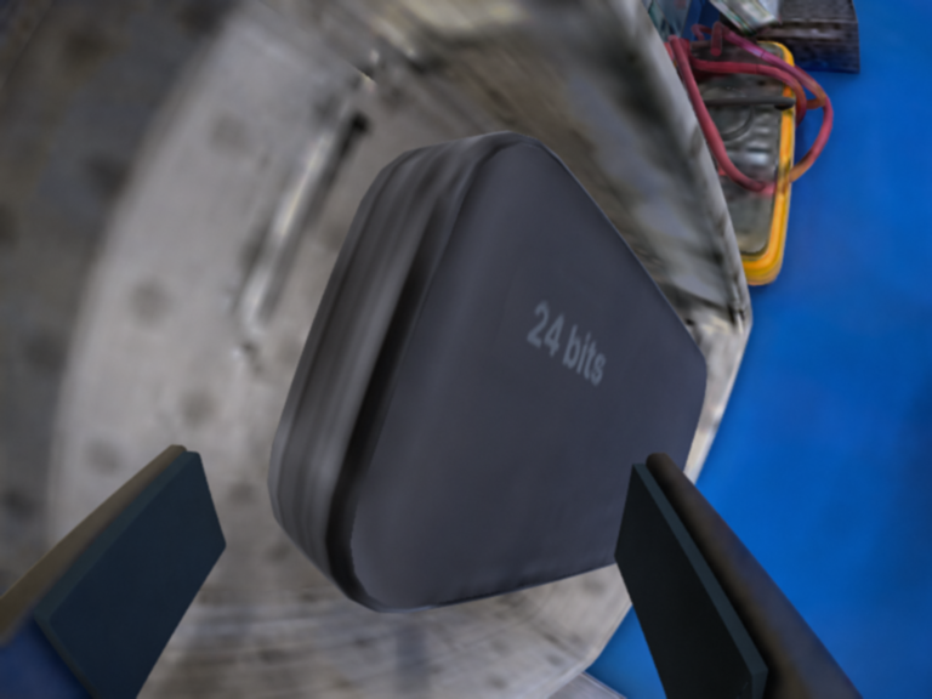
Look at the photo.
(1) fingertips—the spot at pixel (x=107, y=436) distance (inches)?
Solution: 3.6in
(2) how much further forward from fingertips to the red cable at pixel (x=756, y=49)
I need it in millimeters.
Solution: 183mm
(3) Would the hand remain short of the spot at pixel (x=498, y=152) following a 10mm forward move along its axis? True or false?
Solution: true
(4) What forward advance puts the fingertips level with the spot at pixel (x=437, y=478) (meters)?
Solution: 0.011m
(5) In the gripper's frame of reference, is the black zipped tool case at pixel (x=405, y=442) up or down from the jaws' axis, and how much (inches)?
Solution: up: 0.4in
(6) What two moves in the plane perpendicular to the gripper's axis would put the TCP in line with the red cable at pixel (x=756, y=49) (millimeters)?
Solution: right: 185mm and up: 162mm
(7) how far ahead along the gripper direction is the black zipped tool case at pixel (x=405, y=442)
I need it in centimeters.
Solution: 0.6cm
